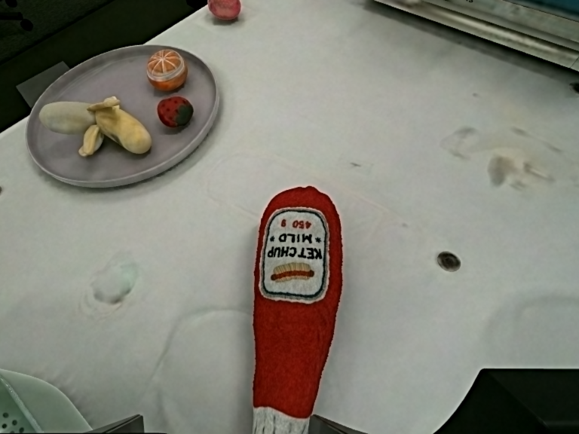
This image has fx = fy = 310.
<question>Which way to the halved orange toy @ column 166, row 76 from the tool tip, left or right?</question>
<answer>Easy: left.</answer>
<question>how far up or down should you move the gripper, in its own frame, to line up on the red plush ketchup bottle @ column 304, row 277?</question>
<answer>Go 19 mm up.</answer>
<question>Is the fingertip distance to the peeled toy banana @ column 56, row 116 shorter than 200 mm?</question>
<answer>no</answer>
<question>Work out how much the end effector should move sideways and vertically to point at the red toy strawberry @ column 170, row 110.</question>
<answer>79 mm left and 145 mm up, roughly.</answer>
